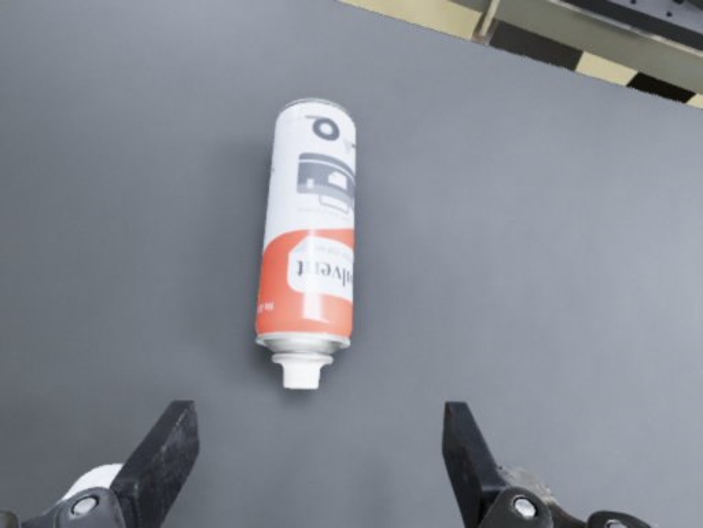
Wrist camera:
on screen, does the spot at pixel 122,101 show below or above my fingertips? Above
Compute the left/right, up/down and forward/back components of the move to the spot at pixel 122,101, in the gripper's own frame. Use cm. left: 15.9; up: 12.9; forward: 18.0
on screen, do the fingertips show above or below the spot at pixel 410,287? Below
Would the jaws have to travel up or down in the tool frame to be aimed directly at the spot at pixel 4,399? down
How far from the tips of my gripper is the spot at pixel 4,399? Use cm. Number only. 19.9
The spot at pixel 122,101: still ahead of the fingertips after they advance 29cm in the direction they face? No
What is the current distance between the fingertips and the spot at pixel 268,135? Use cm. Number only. 20.4
